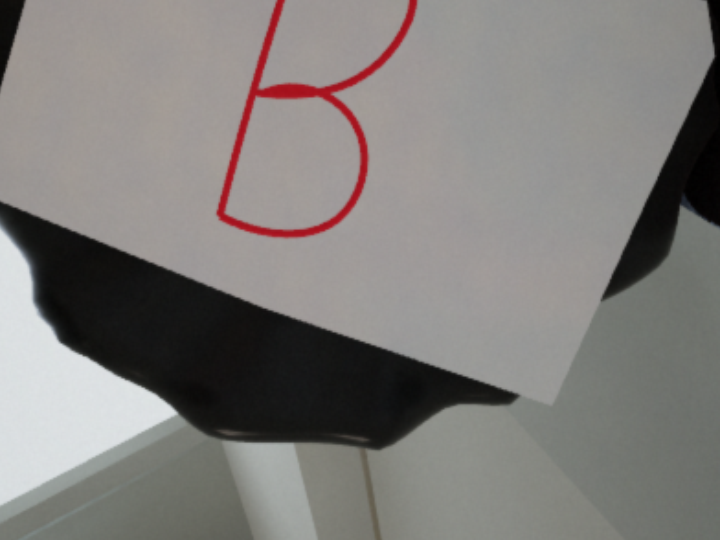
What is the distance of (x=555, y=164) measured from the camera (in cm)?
12.4

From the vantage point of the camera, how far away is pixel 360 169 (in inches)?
4.82

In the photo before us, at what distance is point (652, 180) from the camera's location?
4.92 inches

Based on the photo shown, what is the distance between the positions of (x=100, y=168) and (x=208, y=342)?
0.025m

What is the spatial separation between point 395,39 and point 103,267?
43 mm

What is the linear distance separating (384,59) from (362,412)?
0.140 feet

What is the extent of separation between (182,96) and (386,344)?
38 millimetres

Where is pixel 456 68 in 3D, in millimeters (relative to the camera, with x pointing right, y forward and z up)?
(11, 120, 22)

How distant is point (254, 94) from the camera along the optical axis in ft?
0.392

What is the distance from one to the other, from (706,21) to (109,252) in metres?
0.072

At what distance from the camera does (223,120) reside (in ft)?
0.395

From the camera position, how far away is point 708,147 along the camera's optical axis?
13.4cm

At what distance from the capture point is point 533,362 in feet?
0.427

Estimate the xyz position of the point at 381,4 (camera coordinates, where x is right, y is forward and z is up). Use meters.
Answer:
(0.002, 0.118, 0.029)

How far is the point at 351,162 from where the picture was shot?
0.122 meters

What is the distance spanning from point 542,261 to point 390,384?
23mm

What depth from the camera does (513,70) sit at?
121 mm

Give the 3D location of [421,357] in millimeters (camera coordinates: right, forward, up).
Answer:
(7, 129, -10)
